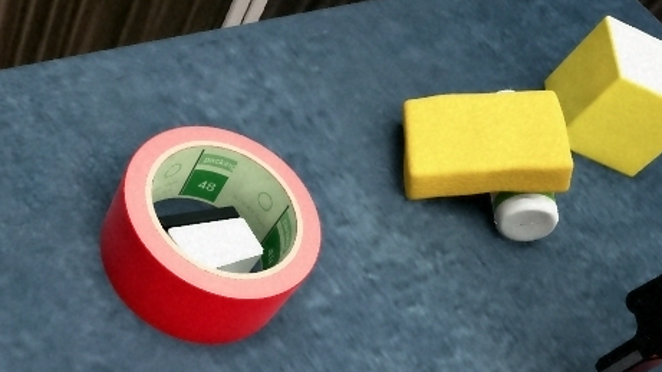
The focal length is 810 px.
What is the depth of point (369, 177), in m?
0.51
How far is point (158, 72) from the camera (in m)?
0.49
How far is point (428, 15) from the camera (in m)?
0.65
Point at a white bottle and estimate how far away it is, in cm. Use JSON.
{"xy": [533, 207], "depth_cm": 49.2}
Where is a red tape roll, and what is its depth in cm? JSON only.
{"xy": [197, 305], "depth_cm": 36.4}
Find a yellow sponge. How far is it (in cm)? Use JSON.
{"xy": [451, 135], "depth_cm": 50.0}
